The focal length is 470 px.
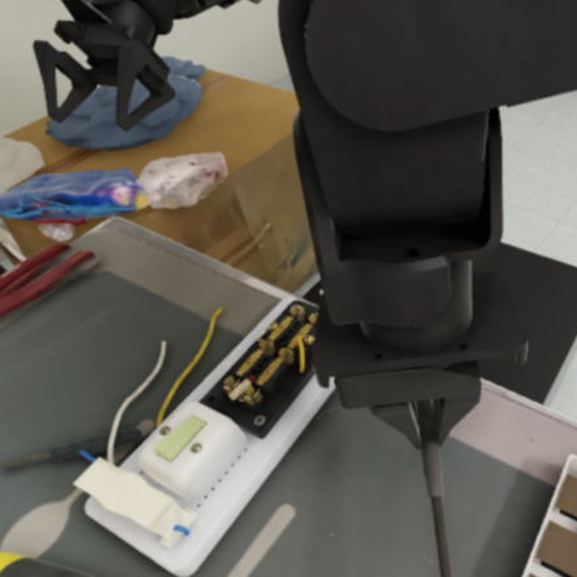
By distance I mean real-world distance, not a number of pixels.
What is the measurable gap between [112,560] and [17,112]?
1.815 metres

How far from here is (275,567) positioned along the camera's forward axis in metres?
0.304

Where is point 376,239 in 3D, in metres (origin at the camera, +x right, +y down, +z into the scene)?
(0.041, -0.019, 0.199)

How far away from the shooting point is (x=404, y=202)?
171mm

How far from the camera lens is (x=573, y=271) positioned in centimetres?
98.6

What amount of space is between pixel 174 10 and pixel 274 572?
26.23 inches

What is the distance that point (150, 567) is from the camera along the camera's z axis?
1.089 feet

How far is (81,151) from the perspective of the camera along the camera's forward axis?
1272mm

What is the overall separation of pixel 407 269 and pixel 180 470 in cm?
22.6

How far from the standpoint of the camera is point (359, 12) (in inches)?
4.65

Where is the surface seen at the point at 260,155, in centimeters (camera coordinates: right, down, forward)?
(-2.5, -27.3, 111.5)

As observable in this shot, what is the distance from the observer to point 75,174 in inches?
44.31

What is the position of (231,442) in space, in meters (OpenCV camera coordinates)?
(-0.032, 0.113, 0.348)

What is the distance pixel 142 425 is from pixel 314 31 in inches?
14.38

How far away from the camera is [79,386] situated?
0.472 meters

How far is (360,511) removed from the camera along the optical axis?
0.312 meters
